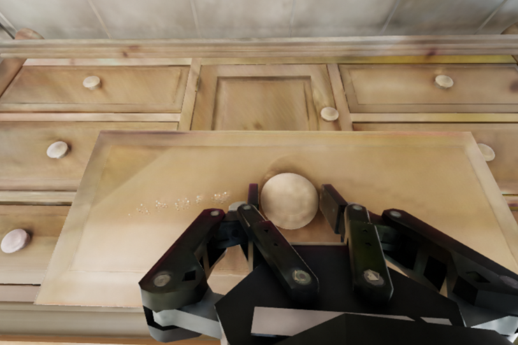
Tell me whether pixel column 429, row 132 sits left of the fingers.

No

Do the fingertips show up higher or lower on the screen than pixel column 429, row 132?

Lower

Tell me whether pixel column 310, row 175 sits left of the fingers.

No

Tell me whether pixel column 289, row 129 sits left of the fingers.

No

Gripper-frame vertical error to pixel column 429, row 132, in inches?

1.5 in up

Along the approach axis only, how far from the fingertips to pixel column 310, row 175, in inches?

0.9 in

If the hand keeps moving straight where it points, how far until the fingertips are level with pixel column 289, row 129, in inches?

15.5 in

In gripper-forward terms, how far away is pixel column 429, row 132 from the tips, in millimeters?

62 mm

